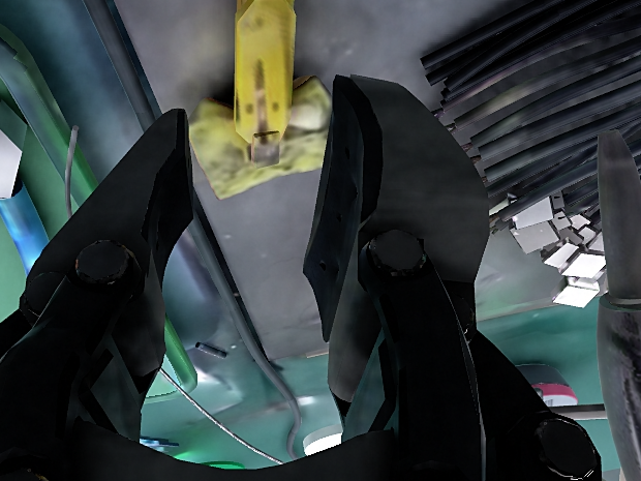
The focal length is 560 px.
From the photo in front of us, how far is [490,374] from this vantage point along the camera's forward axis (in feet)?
0.300

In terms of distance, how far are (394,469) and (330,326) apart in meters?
0.056

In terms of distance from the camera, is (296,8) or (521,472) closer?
(521,472)

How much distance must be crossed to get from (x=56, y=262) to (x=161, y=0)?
78 millimetres

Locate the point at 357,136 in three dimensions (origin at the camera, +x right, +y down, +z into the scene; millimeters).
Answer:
(6, -17, 90)

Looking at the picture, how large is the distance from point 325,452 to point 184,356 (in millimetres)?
196

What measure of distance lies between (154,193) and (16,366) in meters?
0.043

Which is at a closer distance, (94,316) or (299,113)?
(94,316)

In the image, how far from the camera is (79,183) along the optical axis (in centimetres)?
15.0

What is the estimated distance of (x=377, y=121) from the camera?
0.284 ft

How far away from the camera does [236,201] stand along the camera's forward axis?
0.662 feet

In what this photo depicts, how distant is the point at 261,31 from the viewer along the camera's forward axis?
0.135 m

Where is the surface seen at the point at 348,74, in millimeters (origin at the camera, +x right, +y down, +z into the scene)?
(8, -51, 166)

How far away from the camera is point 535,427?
3.29 inches

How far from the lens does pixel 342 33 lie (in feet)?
0.504

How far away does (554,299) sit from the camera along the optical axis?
0.902ft

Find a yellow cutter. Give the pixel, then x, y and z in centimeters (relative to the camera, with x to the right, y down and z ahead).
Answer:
(271, 93), at (-1.4, -4.1, 14.9)

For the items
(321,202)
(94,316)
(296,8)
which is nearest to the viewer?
(94,316)
